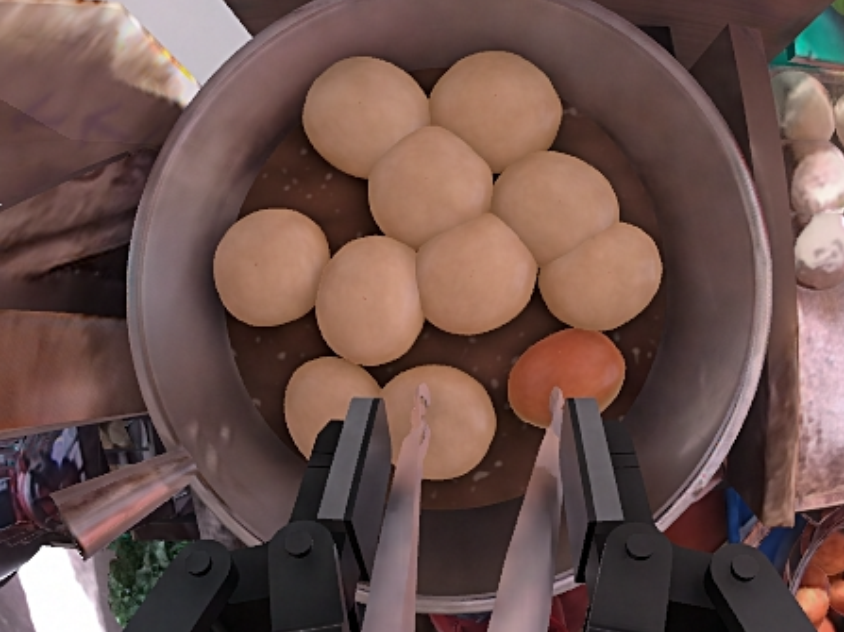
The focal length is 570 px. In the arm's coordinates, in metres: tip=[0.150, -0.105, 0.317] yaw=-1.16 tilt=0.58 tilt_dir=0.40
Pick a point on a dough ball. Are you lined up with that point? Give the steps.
Dough ball: at (506, 106)
Where the gripper would land: (481, 368)
Gap right in the picture ≈ 0.014 m
Gap up in the picture ≈ 0.157 m
Picture right, in the arm's axes = (cos(yaw), sin(yaw)) = (cos(-1.16), sin(-1.16)) = (0.399, -0.917)
Picture up, in the arm's axes = (-sin(yaw), cos(yaw)) = (0.917, 0.399)
Move = gap right · picture right + gap up · picture up = 0.014 · (0.399, -0.917) + 0.157 · (0.917, 0.399) = (0.150, 0.050) m
Target = tip + move = (0.150, -0.105) + (0.150, 0.050) = (0.300, -0.055) m
Length of the move = √(0.150² + 0.050²) = 0.158 m
Lined up (within 0.02 m)? 0.158 ≥ 0.02, so no
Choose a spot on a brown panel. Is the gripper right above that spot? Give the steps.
Brown panel: at (46, 61)
Where the gripper would land: (481, 368)
Gap right in the picture ≈ -0.222 m
Gap up in the picture ≈ 0.166 m
Picture right, in the arm's axes = (cos(yaw), sin(yaw)) = (cos(-1.16), sin(-1.16)) = (0.399, -0.917)
Picture up, in the arm's axes = (-sin(yaw), cos(yaw)) = (0.917, 0.399)
Move = gap right · picture right + gap up · picture up = -0.222 · (0.399, -0.917) + 0.166 · (0.917, 0.399) = (0.064, 0.270) m
Target = tip + move = (0.150, -0.105) + (0.064, 0.270) = (0.214, 0.165) m
Length of the move = √(0.064² + 0.270²) = 0.277 m
Lined up (within 0.02 m)? 0.277 ≥ 0.02, so no
